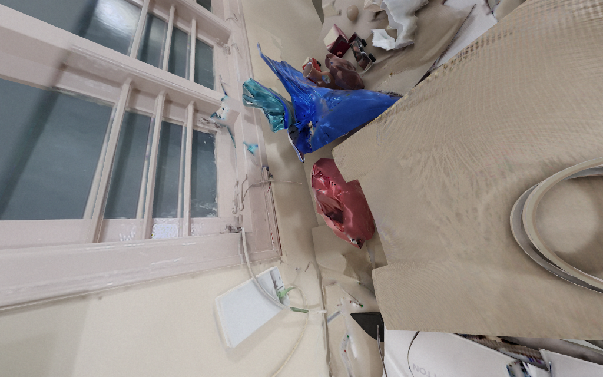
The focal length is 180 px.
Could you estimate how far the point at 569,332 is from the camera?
0.424 ft

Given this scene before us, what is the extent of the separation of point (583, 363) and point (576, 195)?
8.03 inches

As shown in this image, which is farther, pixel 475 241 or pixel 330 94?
pixel 330 94

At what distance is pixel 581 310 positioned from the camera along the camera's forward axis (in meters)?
0.127

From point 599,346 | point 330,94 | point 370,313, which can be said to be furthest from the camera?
point 330,94

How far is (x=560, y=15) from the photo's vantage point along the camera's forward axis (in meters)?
0.145

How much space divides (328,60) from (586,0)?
0.409 m

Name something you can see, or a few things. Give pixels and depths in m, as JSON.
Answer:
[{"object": "white tape roll", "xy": [530, 215], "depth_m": 0.126}, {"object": "crumpled white scrap", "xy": [406, 36], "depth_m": 0.338}, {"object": "teal metallic wrapper", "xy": [274, 115], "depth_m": 0.391}, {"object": "white cable", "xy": [278, 304], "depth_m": 0.331}, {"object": "white wall box", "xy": [241, 316], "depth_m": 0.294}, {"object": "blue metallic wrapping paper", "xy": [318, 128], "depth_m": 0.394}]

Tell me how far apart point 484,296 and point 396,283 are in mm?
77

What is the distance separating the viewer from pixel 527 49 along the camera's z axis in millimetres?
156

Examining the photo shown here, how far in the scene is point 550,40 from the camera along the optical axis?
5.83 inches

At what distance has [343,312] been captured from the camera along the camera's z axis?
381 mm

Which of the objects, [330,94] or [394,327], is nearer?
[394,327]

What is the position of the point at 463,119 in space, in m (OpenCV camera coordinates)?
(0.167, -0.071, 0.183)

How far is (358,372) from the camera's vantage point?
1.077ft

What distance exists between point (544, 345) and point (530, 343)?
1.1cm

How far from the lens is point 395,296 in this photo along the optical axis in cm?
21.4

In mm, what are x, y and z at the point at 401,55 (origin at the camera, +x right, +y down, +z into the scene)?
(203, -270, 361)
